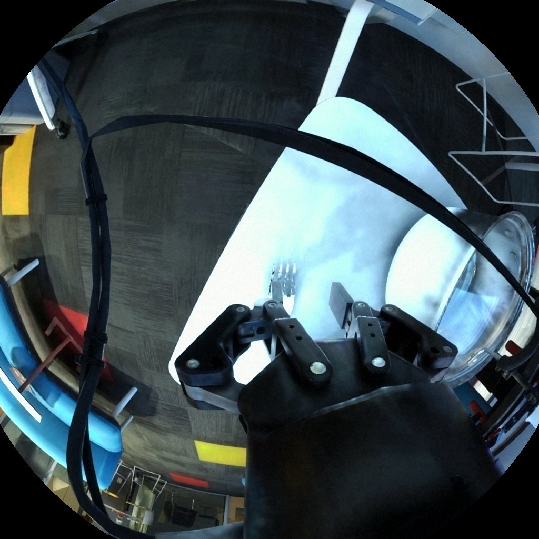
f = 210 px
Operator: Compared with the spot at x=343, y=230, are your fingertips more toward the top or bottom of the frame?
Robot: The fingertips are closer to the bottom edge than the spot at x=343, y=230.
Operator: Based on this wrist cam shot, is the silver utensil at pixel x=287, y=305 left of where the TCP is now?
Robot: yes
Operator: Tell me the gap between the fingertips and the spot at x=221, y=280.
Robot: I'd put it at 8.1 centimetres.
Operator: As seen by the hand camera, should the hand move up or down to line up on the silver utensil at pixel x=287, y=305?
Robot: The gripper should go down.
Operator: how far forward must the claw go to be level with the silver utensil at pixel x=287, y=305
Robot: Approx. 2.8 centimetres.
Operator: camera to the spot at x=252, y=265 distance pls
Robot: 19.6 centimetres from the camera.
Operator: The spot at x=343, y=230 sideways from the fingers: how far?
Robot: Roughly 3.9 centimetres to the right.
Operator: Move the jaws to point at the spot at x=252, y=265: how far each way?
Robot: Go 4.5 centimetres to the left and 1.2 centimetres up.
